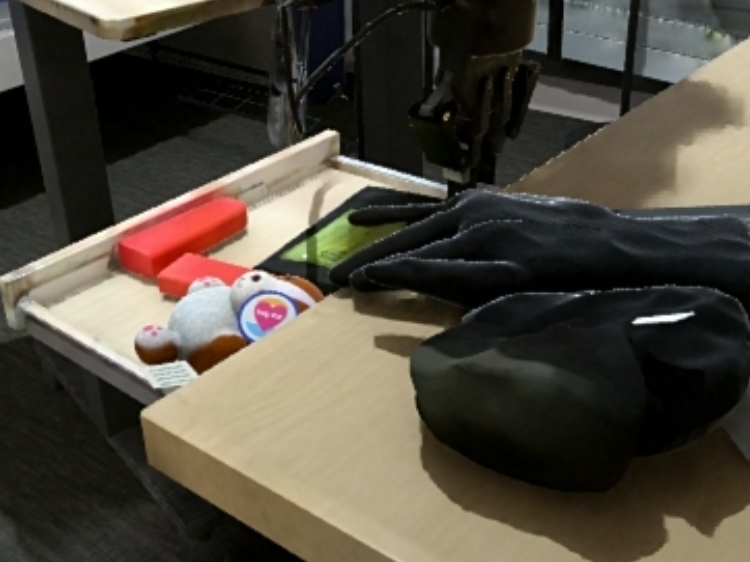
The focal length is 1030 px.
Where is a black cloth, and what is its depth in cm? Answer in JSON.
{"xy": [614, 386], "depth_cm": 39.5}
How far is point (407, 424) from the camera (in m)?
0.473
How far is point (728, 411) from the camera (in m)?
0.409
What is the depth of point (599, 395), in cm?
38.9
